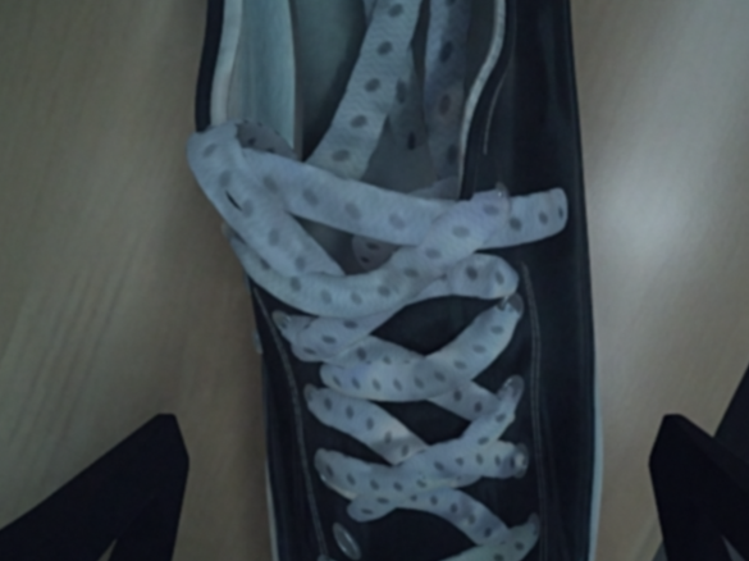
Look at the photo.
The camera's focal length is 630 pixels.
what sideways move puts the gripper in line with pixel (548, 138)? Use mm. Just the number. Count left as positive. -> -25
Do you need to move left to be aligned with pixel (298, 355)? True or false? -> True.
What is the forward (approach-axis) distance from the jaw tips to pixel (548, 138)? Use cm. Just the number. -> 3.7
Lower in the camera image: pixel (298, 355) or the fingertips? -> The fingertips.
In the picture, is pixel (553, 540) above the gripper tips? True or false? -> False.
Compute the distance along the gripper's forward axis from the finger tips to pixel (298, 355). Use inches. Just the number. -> 0.2
